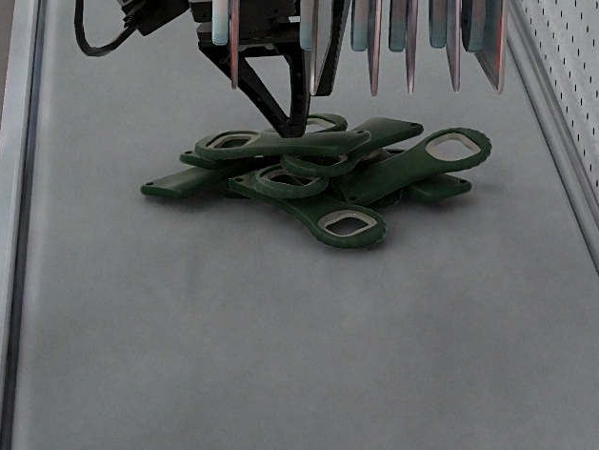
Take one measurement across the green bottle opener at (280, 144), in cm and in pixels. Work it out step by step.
Actual size: about 10.6 cm
Edge pixels: (195, 144), (362, 144)
Size in pixels = 362 - 195 = 167 px
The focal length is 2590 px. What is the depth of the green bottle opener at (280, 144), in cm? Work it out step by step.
Distance from the camera = focal length * actual size / size in pixels = 2590 * 10.6 / 167 = 164.4 cm
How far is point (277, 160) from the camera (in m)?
1.59
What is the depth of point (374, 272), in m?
1.49
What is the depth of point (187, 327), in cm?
141.1
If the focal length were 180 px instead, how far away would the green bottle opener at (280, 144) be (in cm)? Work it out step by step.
Distance from the camera = focal length * actual size / size in pixels = 180 * 10.6 / 167 = 11.4 cm
